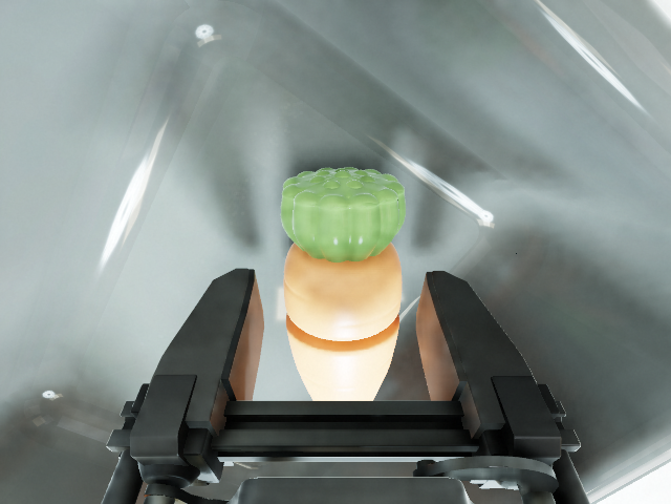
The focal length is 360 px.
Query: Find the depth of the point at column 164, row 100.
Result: about 4.0 inches
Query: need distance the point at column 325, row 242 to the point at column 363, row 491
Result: about 2.1 inches
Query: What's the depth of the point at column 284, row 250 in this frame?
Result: about 5.0 inches
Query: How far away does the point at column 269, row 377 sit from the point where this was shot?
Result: about 6.1 inches
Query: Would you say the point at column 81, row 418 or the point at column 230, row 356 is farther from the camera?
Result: the point at column 81, row 418
